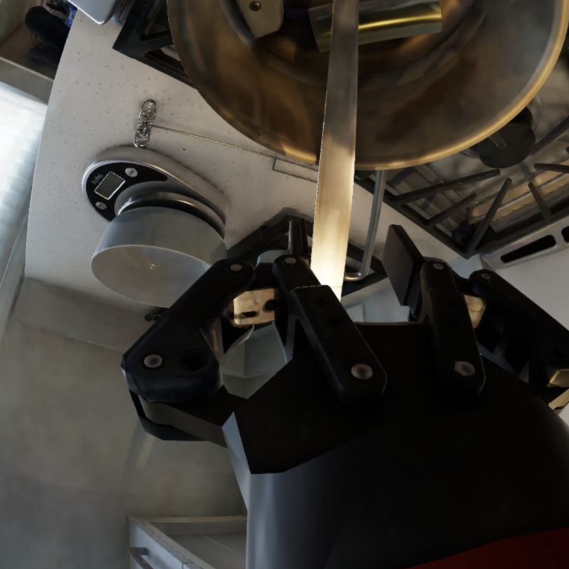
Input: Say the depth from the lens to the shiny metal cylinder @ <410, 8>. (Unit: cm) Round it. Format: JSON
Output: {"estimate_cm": 16}
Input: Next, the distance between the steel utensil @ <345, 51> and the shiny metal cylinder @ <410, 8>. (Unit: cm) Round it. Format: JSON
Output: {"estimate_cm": 6}
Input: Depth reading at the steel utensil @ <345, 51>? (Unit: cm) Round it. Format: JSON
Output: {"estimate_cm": 16}
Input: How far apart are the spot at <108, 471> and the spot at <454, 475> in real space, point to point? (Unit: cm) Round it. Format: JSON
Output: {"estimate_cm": 90}
